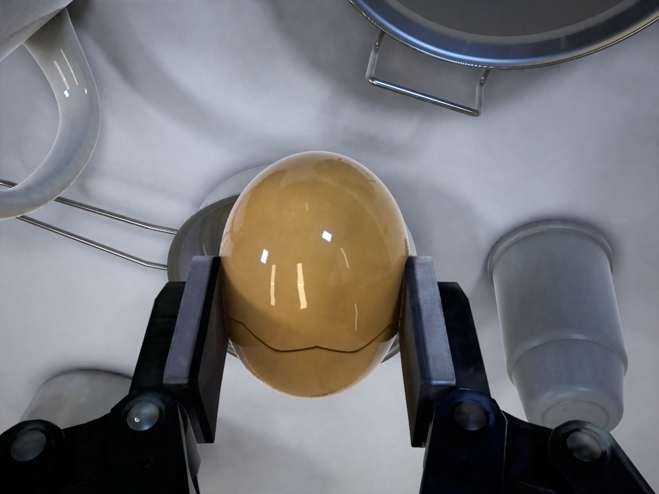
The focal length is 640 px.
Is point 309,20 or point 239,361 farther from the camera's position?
point 239,361

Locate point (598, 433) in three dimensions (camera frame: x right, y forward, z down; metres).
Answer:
(0.045, 0.107, 0.031)

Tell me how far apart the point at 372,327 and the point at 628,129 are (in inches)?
5.03

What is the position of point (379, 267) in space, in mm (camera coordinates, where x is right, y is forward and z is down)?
(10, 131, 4)

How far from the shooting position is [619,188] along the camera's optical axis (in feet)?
0.739

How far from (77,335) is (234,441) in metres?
0.109

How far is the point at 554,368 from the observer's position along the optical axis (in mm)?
196

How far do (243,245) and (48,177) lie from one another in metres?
0.083

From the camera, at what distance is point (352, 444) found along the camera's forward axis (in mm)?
356

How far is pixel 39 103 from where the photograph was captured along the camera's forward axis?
23.5 cm

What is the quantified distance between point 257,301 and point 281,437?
0.816 feet

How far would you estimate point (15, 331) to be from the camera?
33.0cm

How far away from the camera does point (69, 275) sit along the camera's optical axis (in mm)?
296

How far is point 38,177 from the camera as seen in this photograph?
18.4 cm

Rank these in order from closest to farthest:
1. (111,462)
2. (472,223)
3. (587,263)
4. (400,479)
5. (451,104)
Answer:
(111,462), (451,104), (587,263), (472,223), (400,479)

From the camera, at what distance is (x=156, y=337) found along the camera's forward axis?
0.129m

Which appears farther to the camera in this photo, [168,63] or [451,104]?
[168,63]
